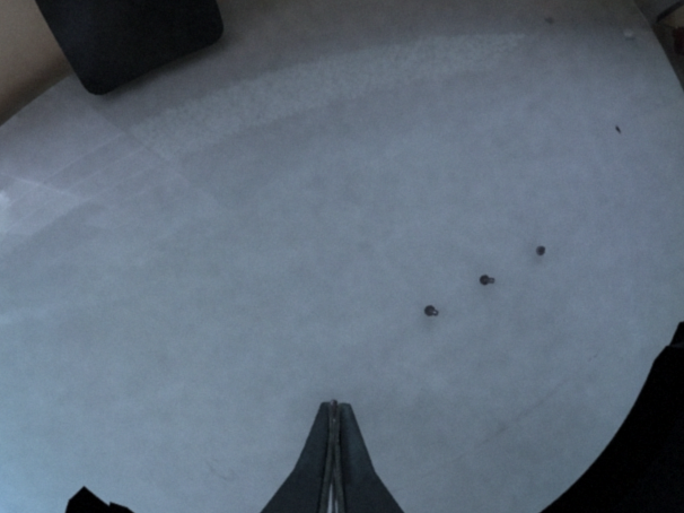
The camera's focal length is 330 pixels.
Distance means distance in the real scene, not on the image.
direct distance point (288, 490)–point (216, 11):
0.17 metres.
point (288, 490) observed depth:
0.06 metres.
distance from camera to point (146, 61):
0.11 metres.
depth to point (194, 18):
0.11 metres.
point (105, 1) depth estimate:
0.08 metres.
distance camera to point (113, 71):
0.11 metres.
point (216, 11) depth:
0.11 metres.
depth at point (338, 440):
0.08 metres.
